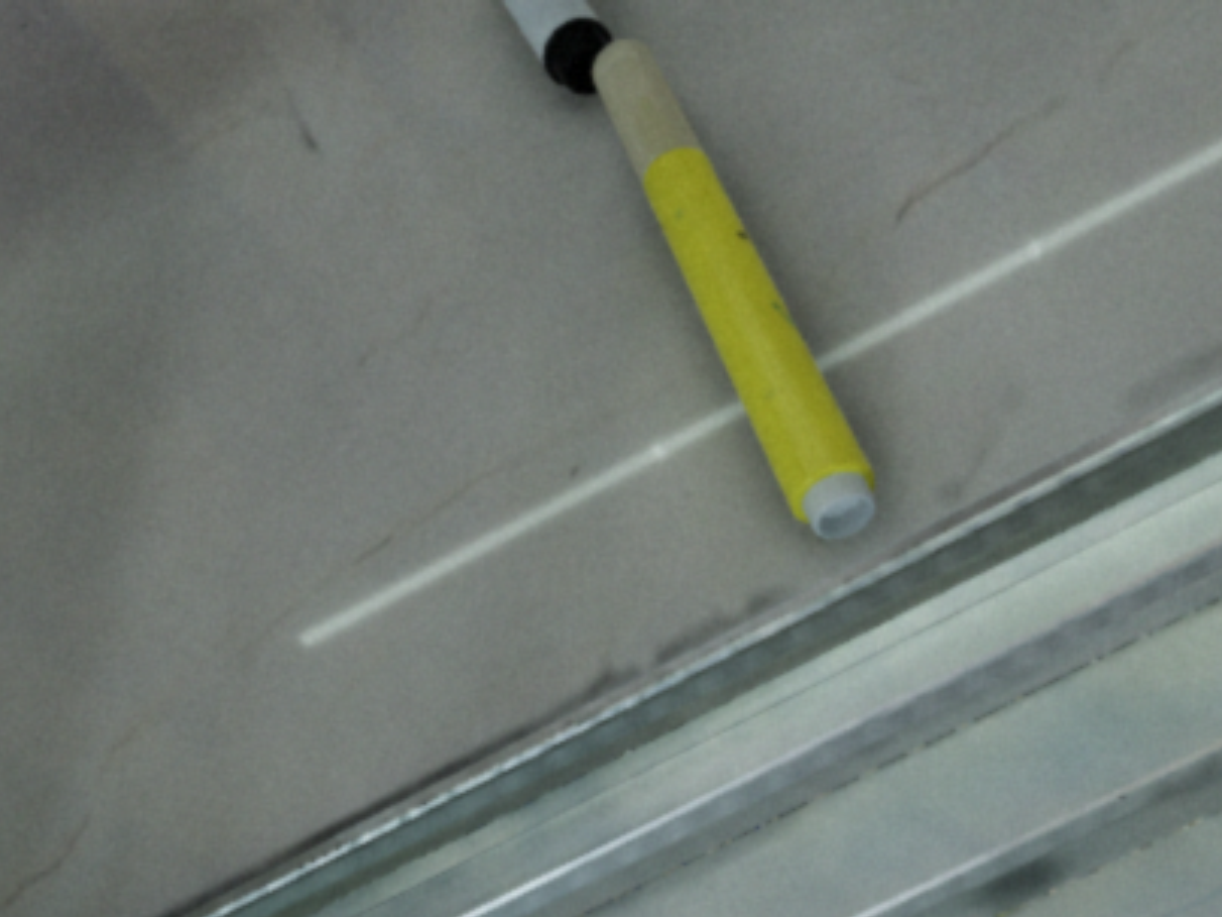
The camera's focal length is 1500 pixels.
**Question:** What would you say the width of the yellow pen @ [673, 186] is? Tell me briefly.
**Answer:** Looks like 1.5 centimeters.

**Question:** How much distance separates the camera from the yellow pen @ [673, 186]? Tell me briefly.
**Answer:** Maybe 30.6 centimeters.

